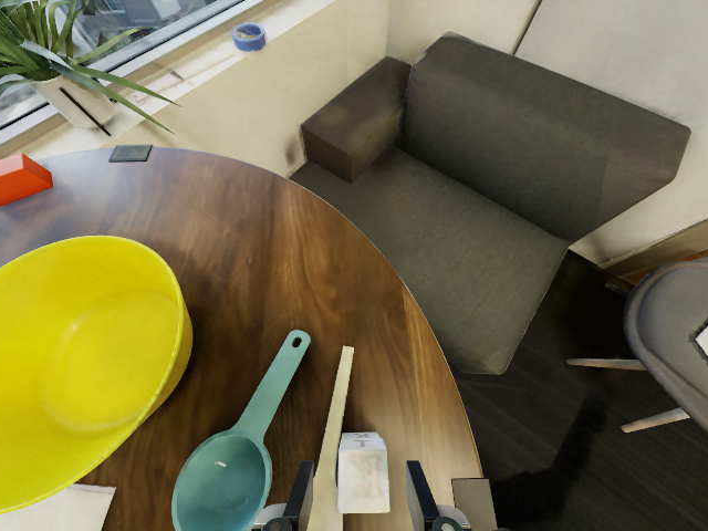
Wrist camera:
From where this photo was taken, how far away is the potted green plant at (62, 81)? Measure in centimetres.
Along the camera's viewing axis, the potted green plant at (62, 81) is 52.2 cm out.
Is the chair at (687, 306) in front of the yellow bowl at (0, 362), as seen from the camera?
no
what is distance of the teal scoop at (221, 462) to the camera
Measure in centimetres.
The teal scoop at (221, 462) lies at roughly 19.6 cm from the camera.
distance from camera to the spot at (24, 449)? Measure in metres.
The spot at (24, 449) lies at roughly 0.179 m from the camera.
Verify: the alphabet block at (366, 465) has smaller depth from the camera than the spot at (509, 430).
yes
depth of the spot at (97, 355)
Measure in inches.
Seen from the camera, the spot at (97, 355) lies at a depth of 9.0 in.
